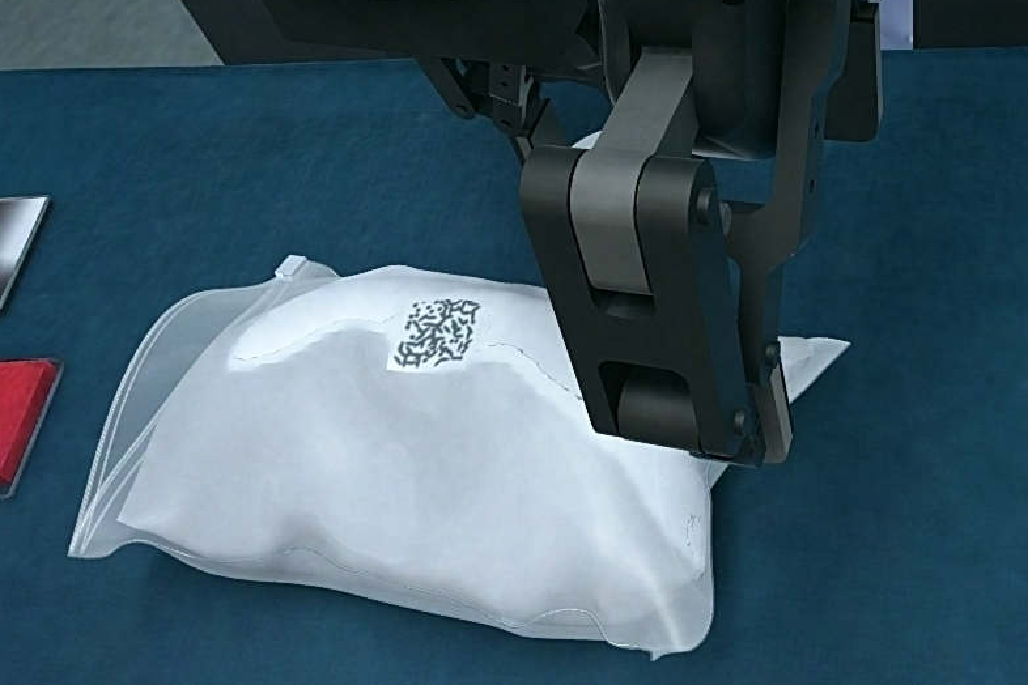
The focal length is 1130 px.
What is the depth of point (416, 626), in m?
0.462
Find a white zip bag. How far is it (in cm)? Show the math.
Pixel: (228, 441)
Endpoints: (387, 602), (441, 299)
Size in the image = sqrt((441 - 387)^2 + (602 - 299)^2) = 308 px
Real size ≈ 11.6 cm
Distance = focal length * real size / size in the image = 1130 * 11.6 / 308 = 42.6 cm
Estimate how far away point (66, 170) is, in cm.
65.4
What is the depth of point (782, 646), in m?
0.429
